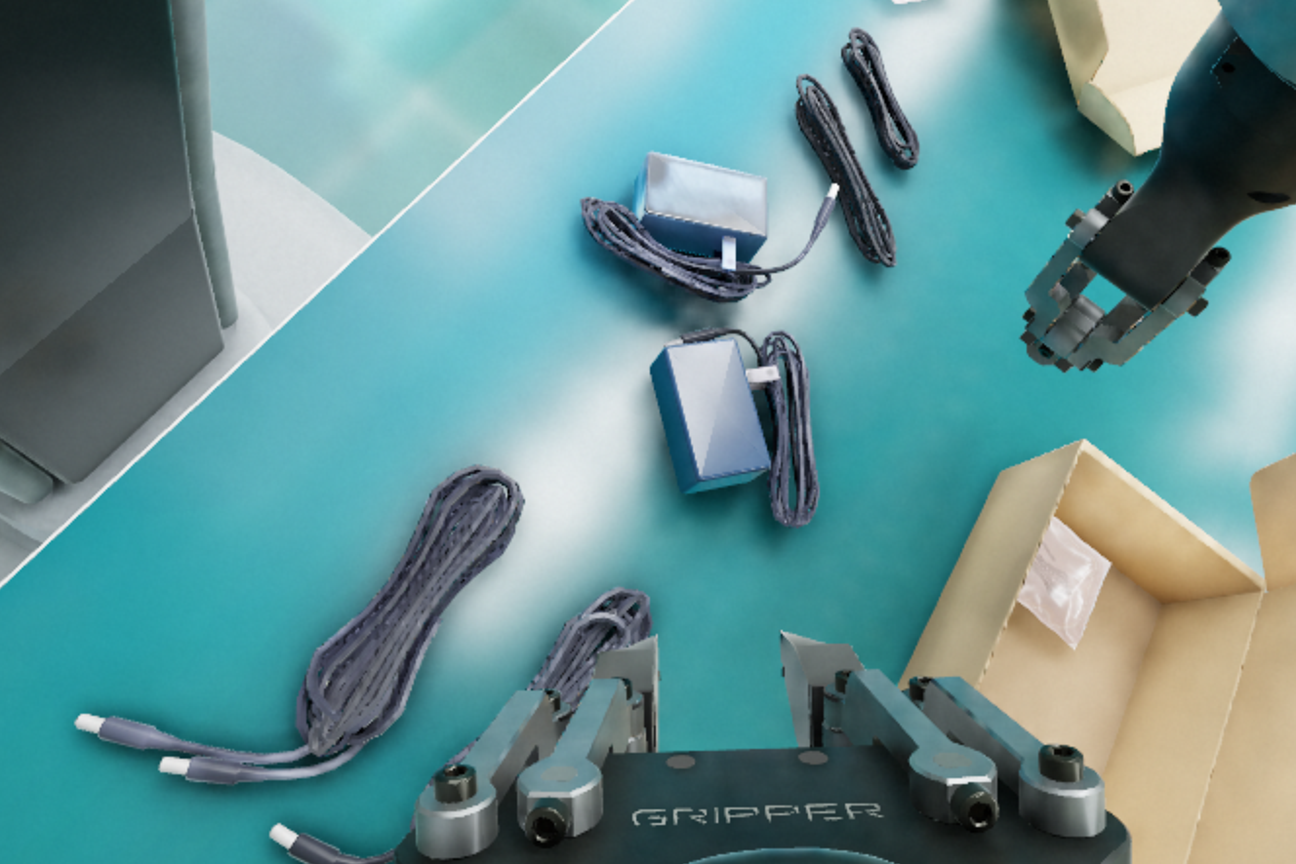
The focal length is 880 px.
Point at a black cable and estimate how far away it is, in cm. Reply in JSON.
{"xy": [828, 133], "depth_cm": 42.7}
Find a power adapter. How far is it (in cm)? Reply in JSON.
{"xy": [664, 207], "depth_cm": 37.3}
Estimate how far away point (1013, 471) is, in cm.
39.9
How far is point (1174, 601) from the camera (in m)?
0.406
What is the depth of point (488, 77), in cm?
127.2
